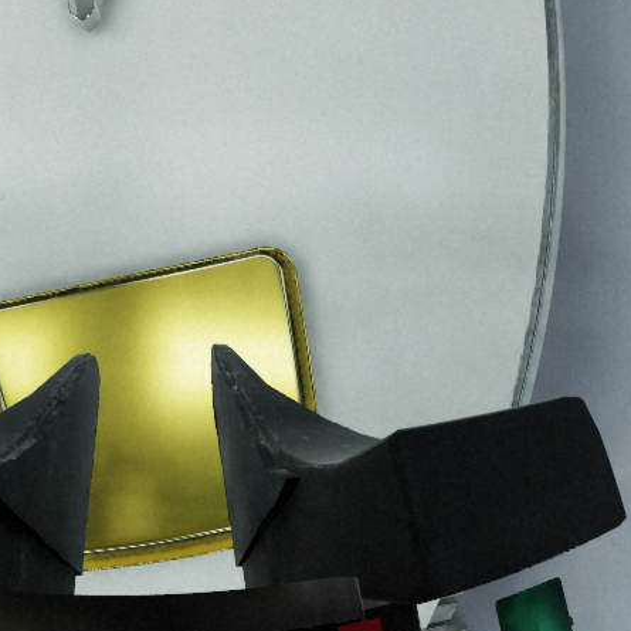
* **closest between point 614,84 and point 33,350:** Point 33,350
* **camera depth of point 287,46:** 25.3 cm
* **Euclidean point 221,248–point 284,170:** 5.2 cm
